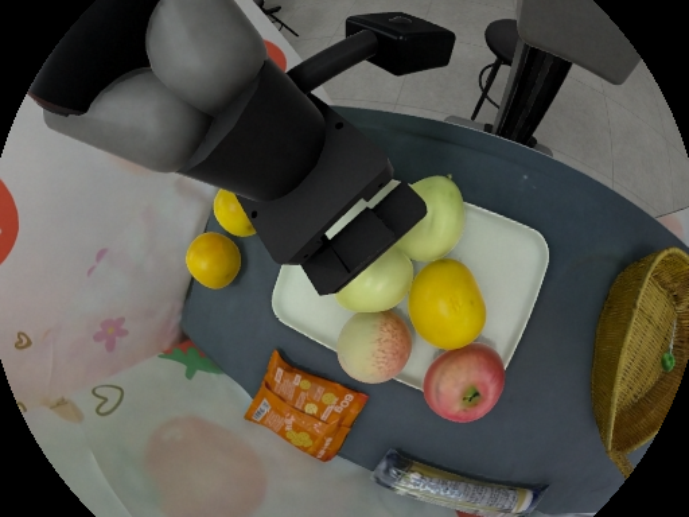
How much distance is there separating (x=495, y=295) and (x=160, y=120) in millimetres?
307

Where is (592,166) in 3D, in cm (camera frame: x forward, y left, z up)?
(69.3, -119.3, 44.3)

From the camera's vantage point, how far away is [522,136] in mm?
496

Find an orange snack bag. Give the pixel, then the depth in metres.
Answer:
(319, 409), 0.283 metres

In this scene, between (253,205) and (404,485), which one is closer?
(253,205)

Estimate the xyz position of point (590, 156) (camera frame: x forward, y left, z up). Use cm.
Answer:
(69.6, -119.2, 49.3)

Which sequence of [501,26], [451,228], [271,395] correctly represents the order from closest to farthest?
[451,228]
[271,395]
[501,26]

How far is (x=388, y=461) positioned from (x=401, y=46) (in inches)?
15.86

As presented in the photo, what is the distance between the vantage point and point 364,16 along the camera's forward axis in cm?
7.9

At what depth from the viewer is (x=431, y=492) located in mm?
204

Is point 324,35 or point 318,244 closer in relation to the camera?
point 318,244

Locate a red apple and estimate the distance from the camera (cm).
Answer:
[482,381], 18.1 cm

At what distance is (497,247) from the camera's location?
24.4 centimetres

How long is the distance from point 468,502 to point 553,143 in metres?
1.33

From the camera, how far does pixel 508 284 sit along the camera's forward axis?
238 mm

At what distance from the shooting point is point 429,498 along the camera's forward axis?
0.664 feet

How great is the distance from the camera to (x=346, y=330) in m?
0.24

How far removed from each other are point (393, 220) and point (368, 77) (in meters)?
1.41

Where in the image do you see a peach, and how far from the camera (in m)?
[372,361], 0.216 m

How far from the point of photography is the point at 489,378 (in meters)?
0.18

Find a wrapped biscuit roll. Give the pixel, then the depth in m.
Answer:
(442, 486), 0.206 m

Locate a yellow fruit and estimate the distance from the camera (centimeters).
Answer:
(440, 307), 19.7 centimeters
